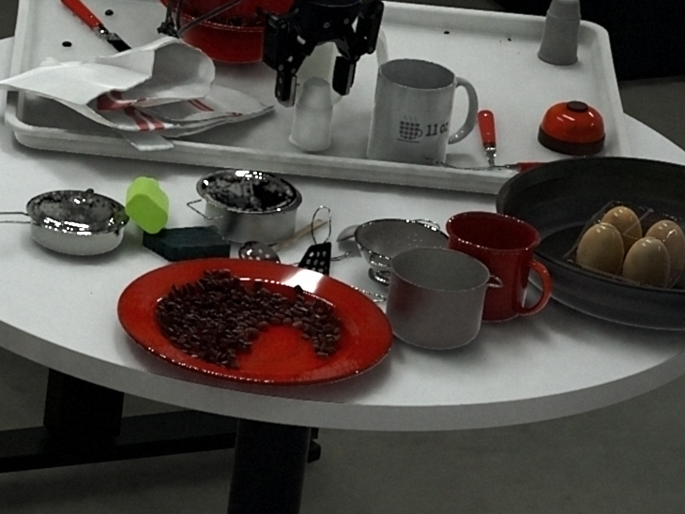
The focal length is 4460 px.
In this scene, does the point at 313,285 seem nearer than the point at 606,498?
Yes

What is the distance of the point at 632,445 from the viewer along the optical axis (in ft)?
18.648

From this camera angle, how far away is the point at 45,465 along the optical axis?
533.3cm

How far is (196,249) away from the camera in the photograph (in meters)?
4.318

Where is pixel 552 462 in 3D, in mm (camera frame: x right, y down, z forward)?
(264, 259, 5615)

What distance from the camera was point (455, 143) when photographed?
4.612m

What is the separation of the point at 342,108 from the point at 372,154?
0.453 ft

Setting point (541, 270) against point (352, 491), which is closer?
point (541, 270)

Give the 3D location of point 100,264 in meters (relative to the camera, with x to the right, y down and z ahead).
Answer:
(-0.233, 0.007, 4.292)

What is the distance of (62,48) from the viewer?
4753 mm

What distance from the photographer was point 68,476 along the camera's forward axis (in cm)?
542.7

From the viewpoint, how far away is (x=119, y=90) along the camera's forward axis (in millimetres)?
4503

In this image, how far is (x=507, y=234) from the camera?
431.9 centimetres

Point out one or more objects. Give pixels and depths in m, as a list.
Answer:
- silver cookware (258,198): 4.378 m
- red mug (499,241): 4.325 m
- white mug (399,98): 4.526 m
- small white bottle (305,136): 4.581 m
- round metal cookware (84,207): 4.321 m
- grey metal container (447,298): 4.178 m

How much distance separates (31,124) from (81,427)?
854 mm

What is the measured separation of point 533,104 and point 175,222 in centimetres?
53.9

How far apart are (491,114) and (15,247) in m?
0.633
